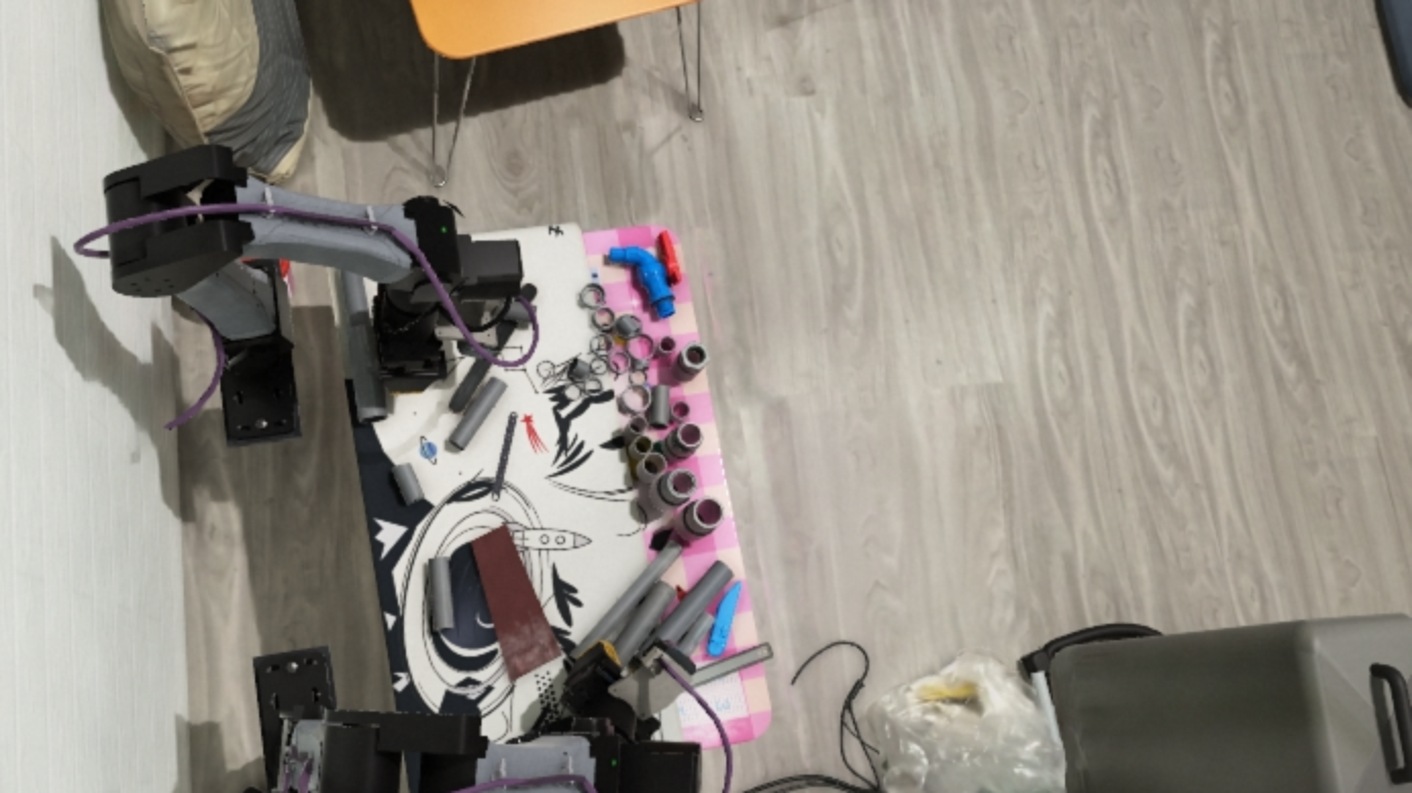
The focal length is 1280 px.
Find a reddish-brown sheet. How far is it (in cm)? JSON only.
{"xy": [507, 577], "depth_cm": 141.6}
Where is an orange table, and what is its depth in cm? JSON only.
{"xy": [451, 37], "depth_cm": 157.8}
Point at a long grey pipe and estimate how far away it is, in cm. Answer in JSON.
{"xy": [672, 624], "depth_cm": 141.3}
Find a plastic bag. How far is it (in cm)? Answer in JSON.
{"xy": [955, 753], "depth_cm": 171.0}
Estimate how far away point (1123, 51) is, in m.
2.055
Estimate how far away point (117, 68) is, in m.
1.479
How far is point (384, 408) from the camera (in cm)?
140.9
